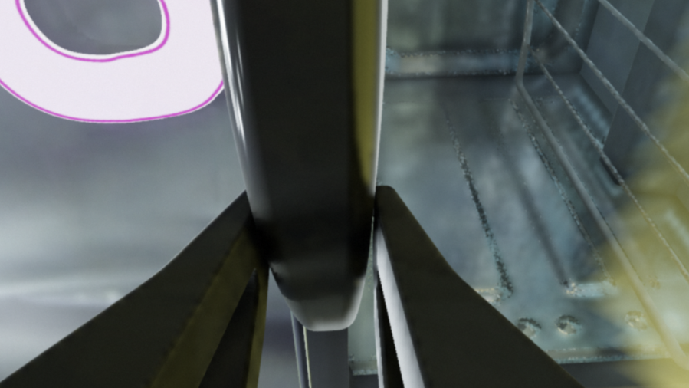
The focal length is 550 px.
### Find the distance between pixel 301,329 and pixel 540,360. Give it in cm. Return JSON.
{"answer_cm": 11.1}

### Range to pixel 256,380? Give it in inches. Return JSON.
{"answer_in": 3.7}

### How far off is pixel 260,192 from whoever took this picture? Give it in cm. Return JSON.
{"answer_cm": 7.4}

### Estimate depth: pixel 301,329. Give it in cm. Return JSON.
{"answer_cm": 15.5}

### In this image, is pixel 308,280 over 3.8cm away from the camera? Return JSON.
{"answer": true}

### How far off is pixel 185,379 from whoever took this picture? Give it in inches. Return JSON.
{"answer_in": 2.2}

